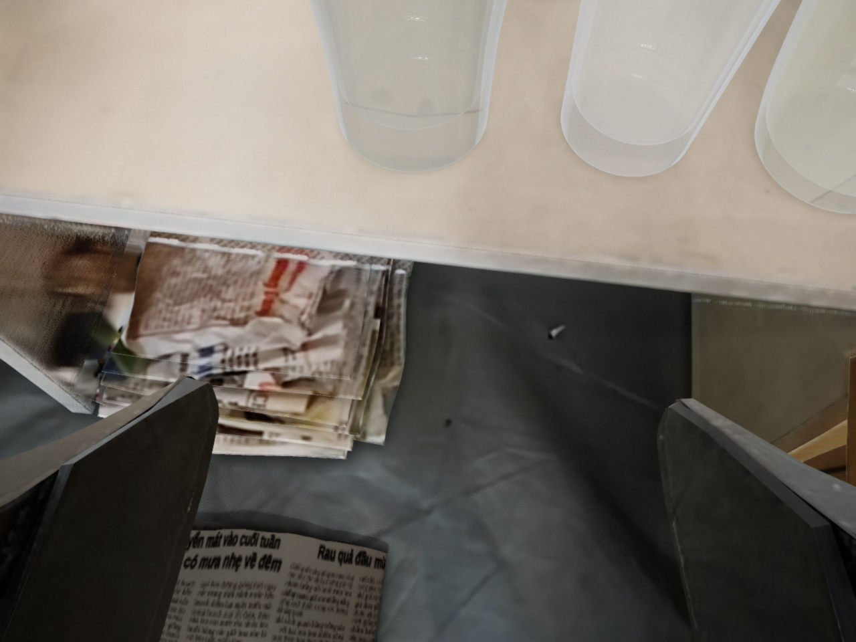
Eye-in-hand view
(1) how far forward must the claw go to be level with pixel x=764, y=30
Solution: 0.194 meters
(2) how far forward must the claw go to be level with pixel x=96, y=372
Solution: 0.200 meters
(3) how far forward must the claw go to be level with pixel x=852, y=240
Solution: 0.105 meters
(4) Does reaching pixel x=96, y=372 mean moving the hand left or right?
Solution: Left
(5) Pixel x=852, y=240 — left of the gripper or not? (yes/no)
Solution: No
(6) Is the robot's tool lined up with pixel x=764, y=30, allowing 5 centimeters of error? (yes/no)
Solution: No
